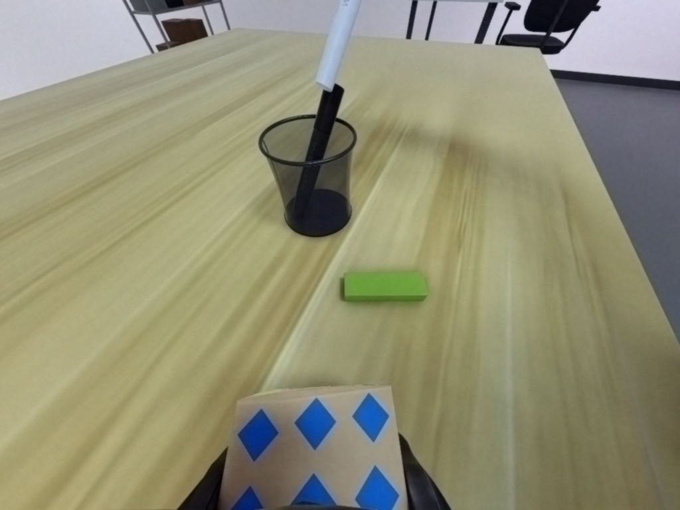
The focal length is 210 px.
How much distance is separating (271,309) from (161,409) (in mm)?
99

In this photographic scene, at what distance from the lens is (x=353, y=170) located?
312mm

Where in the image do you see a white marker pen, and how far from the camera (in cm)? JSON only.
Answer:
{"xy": [335, 43], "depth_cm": 14.5}

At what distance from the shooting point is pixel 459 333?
6.95 inches

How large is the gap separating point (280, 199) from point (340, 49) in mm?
168

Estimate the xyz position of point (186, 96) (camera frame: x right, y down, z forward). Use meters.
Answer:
(-0.357, -0.370, 0.489)

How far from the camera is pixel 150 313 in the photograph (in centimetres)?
19.1

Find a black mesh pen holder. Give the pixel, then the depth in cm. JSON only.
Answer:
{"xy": [317, 212], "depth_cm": 21.1}

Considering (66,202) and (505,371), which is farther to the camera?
(66,202)

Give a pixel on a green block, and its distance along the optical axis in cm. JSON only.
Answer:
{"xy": [368, 284], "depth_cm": 18.8}

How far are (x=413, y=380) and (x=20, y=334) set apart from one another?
335mm

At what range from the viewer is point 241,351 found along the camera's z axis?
171 mm

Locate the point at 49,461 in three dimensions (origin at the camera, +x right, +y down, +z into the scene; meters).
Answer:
(-0.188, 0.133, 0.136)

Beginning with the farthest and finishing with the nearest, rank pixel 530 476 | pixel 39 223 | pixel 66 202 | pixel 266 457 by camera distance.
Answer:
pixel 66 202, pixel 39 223, pixel 530 476, pixel 266 457

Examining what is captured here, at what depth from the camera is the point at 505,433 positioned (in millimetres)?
140

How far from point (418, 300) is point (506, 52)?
0.936 metres

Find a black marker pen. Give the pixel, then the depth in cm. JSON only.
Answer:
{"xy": [313, 153], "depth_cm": 20.7}

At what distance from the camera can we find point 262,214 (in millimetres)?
262

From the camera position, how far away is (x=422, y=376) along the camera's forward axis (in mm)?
159

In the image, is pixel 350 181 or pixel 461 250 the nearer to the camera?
pixel 461 250

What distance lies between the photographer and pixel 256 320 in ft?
0.610
